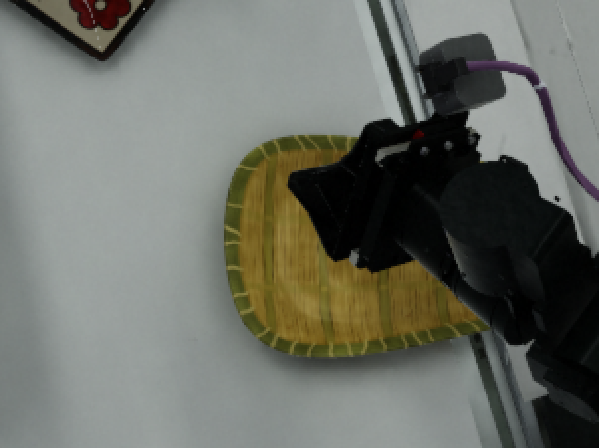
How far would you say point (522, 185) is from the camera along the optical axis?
0.915m

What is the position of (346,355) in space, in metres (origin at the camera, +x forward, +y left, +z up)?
(1.219, -0.034, -0.097)

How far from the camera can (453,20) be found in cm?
132.9

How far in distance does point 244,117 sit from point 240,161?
0.057 metres

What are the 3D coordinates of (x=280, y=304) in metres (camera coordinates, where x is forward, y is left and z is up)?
(1.239, 0.014, -0.060)

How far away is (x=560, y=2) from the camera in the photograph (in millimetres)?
1347

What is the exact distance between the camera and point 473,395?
127.7 centimetres

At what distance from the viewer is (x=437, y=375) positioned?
1.263 meters

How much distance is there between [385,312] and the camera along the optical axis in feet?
4.104

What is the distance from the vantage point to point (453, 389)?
4.142 feet

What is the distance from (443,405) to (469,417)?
22mm

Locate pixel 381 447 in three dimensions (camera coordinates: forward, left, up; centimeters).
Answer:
(124.2, -6.2, -16.8)

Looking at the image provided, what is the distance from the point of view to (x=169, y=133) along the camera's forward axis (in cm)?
126.9

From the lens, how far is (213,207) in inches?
49.67
